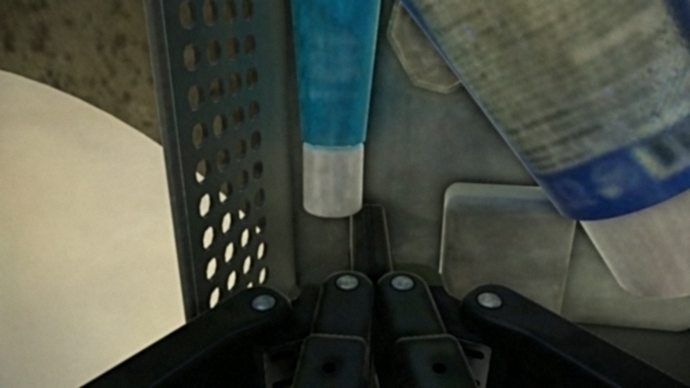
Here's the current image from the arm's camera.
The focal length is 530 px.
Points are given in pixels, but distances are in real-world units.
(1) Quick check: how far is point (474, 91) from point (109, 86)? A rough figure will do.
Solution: I'd say 4 inches.
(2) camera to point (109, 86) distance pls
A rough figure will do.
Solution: Roughly 7 inches from the viewpoint.
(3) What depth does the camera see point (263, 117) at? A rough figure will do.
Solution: Estimated at 6 inches.
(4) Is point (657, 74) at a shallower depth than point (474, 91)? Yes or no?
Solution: yes
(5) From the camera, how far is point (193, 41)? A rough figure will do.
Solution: I'd say 4 inches.
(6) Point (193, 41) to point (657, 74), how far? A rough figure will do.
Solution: I'd say 4 inches.
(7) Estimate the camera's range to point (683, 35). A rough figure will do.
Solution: Depth: 4 inches.
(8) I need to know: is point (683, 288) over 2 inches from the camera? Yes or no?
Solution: yes
